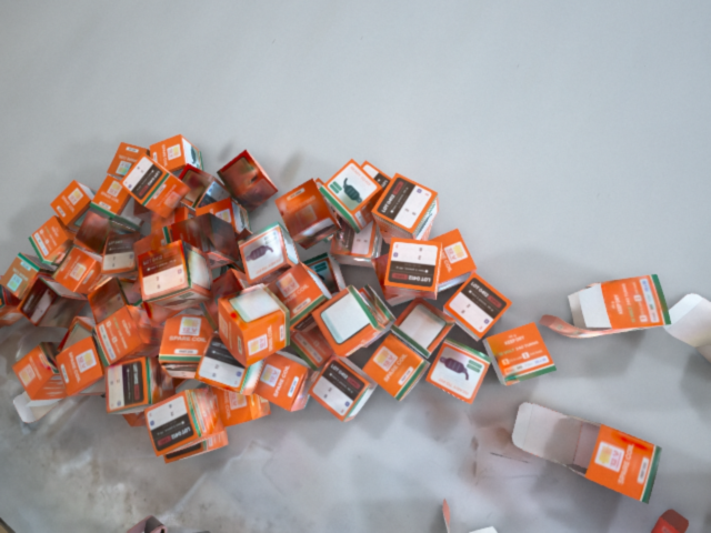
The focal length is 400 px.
<question>Pixel (316, 272) from the closed box at (169, 288), distance? Report lengths in cm.</question>
<answer>15.1 centimeters</answer>
<question>The closed box at (169, 288) is how far from the camera? Report lengths in cm.</question>
<answer>37.9 centimeters</answer>
<question>What's the distance to the open box at (609, 318) from the camera position? Report lengths in cm.</question>
<answer>38.0 centimeters</answer>
